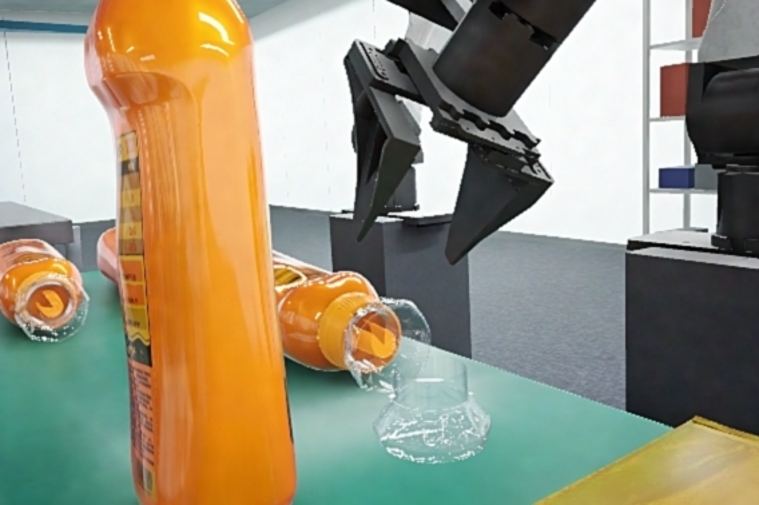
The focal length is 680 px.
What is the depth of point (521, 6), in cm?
37.1
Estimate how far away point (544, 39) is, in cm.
38.8
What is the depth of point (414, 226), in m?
0.880
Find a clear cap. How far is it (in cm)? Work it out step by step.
Location: (372, 353)
Edge pixels: (348, 368), (423, 316)
Span in the image = sqrt((423 - 348)^2 + (368 - 316)^2) = 91 px
Physical span: about 6.2 cm
Distance = focal length * physical span / span in the image = 680 * 6.2 / 91 = 46.3 cm
